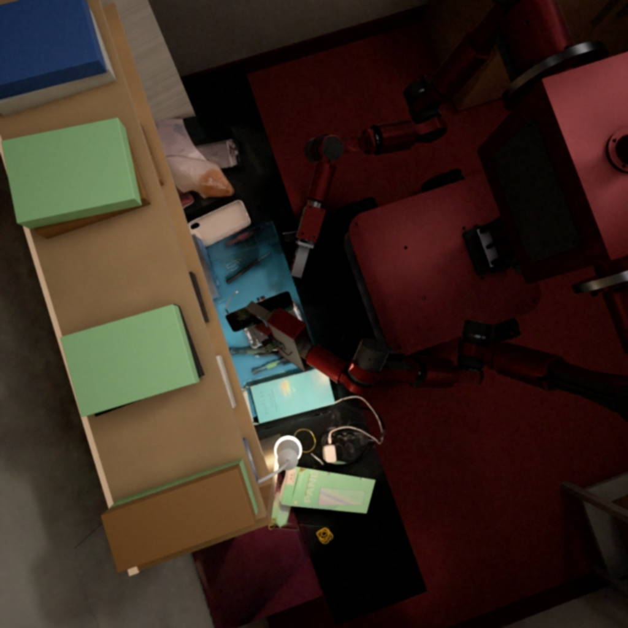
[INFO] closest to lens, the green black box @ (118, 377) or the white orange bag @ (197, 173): green black box
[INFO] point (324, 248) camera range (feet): 6.8
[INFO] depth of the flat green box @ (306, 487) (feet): 4.0
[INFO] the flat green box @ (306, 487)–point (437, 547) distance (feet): 3.5
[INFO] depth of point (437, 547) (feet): 6.6
